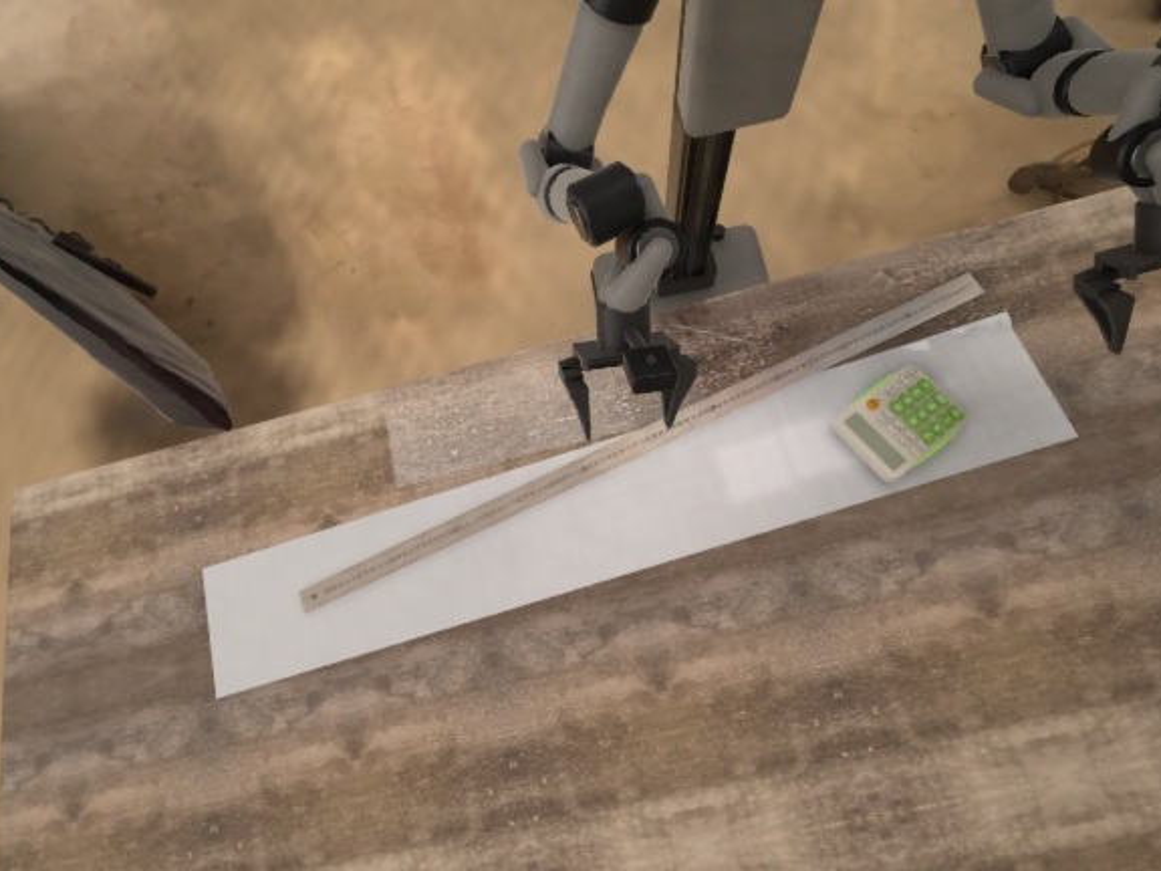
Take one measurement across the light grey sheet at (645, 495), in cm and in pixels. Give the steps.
True span ~ 119.5 cm
Edge pixels: (209, 630), (1039, 374)
Span in pixels = sqrt((1039 - 209)**2 + (630 - 374)**2) = 869 px
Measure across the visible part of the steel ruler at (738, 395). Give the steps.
True span ~ 104.7 cm
Edge pixels: (302, 603), (977, 282)
Span in pixels = sqrt((977 - 302)**2 + (603 - 282)**2) = 747 px
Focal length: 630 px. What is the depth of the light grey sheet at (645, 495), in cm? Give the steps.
Depth = focal length * true span / span in pixels = 630 * 119.5 / 869 = 86.6 cm
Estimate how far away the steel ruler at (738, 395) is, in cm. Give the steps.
Depth = focal length * true span / span in pixels = 630 * 104.7 / 747 = 88.3 cm
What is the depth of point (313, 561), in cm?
91.3
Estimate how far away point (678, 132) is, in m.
1.24
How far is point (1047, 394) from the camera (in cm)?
82.6
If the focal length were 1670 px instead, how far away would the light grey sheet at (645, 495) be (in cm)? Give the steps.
Depth = focal length * true span / span in pixels = 1670 * 119.5 / 869 = 229.6 cm
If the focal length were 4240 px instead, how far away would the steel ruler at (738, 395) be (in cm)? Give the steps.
Depth = focal length * true span / span in pixels = 4240 * 104.7 / 747 = 594.3 cm
